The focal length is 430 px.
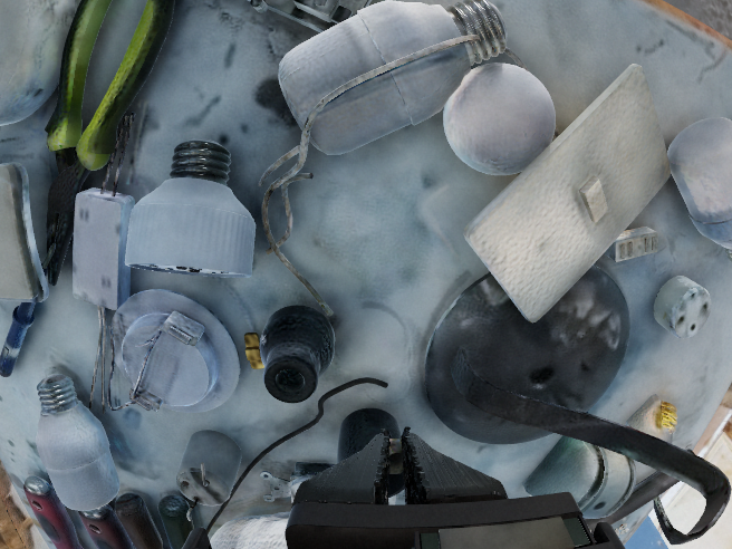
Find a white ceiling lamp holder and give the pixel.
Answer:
(153,349)

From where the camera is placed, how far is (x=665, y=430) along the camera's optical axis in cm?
23.4

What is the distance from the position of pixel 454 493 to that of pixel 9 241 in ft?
0.718

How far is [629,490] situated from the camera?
22.8cm

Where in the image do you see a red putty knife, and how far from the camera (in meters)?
[57,519], 0.262 meters

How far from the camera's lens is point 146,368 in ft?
0.686

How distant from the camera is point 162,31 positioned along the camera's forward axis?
0.152 m

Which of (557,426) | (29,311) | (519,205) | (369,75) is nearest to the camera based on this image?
(369,75)

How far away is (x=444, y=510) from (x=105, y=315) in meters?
0.204

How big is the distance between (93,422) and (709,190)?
366 mm

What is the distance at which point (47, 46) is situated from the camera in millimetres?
138

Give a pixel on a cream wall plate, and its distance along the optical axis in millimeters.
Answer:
(525, 251), 166 millimeters

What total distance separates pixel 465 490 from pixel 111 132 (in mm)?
199

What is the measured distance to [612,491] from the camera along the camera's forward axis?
0.223 m

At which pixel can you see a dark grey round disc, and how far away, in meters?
(522, 366), 0.217 meters

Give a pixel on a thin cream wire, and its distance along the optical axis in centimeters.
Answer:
[375,73], 12.5 centimeters

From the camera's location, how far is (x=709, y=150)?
0.149 meters

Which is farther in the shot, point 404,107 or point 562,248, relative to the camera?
point 562,248

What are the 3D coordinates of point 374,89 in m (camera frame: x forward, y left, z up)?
(0.133, -0.002, 0.061)

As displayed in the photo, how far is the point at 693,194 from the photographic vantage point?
167 millimetres

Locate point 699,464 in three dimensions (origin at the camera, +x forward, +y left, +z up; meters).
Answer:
(0.128, -0.136, -0.081)

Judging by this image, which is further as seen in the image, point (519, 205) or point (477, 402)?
point (477, 402)
